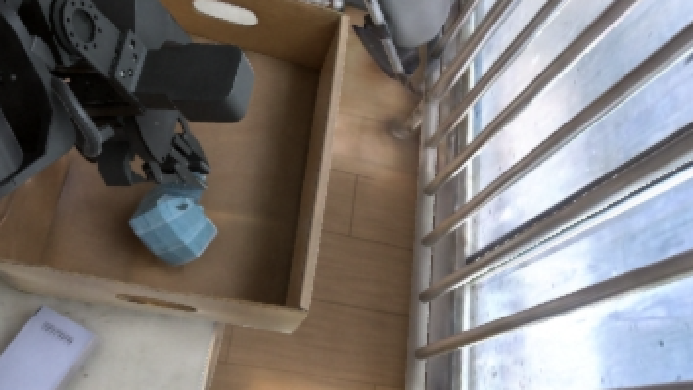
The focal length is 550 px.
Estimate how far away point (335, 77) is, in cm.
58.7
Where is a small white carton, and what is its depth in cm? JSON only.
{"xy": [46, 353], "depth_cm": 49.3}
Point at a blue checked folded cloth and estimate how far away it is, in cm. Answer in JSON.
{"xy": [184, 240], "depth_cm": 53.8}
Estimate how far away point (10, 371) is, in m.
0.48
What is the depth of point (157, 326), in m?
0.56
